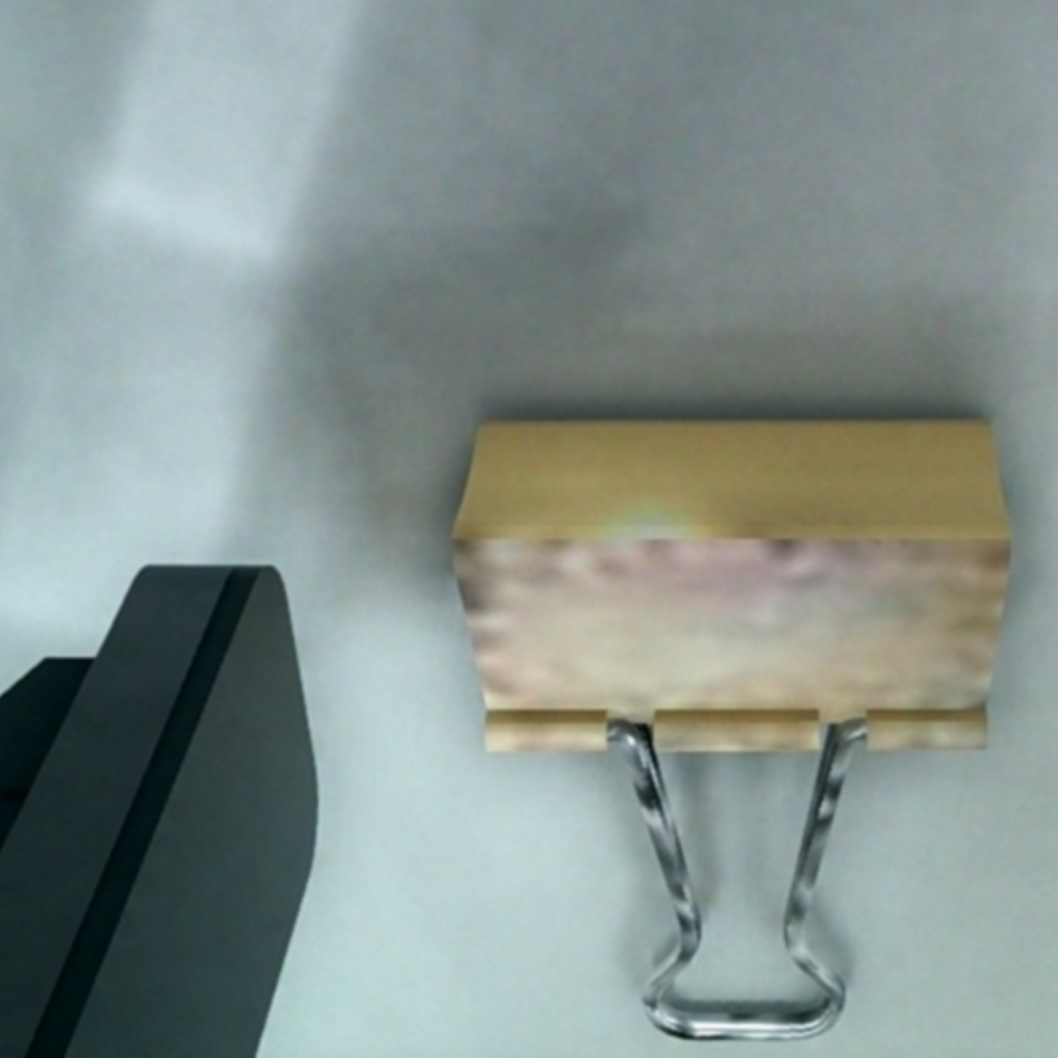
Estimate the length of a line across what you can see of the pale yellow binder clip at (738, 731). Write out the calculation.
Actual span ≈ 3.2 cm
Endpoints: (484, 731), (987, 731)
Apparent span = 987 − 484 = 503 px
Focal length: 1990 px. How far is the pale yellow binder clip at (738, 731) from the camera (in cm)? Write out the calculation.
Depth = focal length × actual span / apparent span = 1990 × 3.2 / 503 = 12.7 cm
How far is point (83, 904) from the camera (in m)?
0.087
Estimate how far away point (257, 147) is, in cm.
11.5
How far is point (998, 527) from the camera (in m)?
0.113
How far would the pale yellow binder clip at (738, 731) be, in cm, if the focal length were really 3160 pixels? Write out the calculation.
Depth = focal length × actual span / apparent span = 3160 × 3.2 / 503 = 20.1 cm
